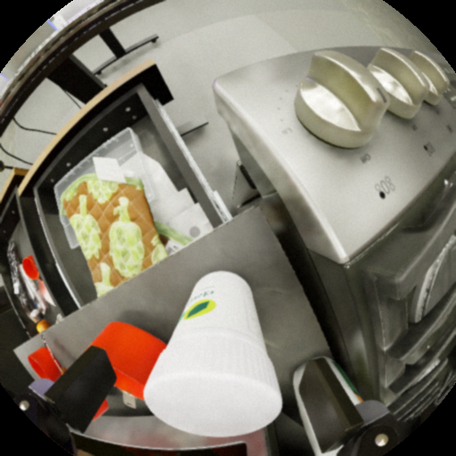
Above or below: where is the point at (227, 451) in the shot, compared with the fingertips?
Below
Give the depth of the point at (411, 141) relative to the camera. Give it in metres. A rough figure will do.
Around 0.07 metres
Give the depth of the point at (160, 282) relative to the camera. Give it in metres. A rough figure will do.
Around 0.16 metres
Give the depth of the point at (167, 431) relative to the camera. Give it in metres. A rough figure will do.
Around 0.12 metres
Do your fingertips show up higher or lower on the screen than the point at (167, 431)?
Higher
